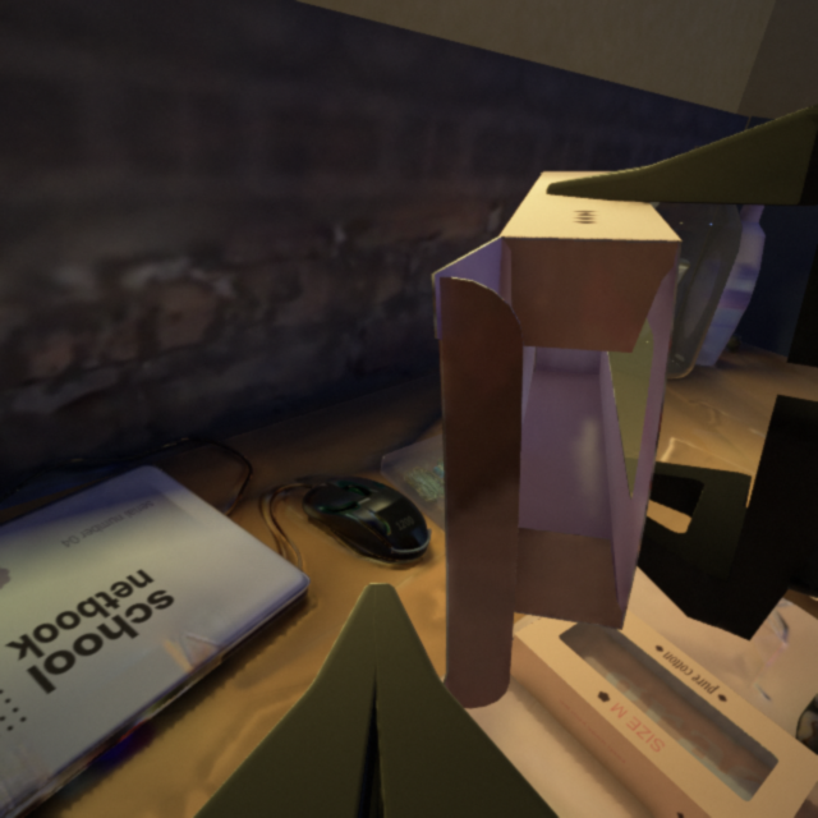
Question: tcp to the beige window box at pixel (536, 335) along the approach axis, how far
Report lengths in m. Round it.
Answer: 0.04

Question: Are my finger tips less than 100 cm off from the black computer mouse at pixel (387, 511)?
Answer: Yes.

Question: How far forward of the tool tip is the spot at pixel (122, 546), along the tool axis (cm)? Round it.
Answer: 29

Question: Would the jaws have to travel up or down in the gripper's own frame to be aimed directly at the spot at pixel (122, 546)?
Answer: down

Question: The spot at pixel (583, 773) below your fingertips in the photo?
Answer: Yes.

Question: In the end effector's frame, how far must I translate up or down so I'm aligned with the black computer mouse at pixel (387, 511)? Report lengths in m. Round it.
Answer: 0.23 down

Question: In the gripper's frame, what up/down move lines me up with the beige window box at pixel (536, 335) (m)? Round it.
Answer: 0.04 up

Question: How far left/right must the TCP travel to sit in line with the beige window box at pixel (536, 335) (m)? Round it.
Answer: 0.03 to the right

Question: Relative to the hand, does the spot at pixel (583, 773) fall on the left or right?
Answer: right

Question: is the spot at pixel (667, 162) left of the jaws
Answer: No.

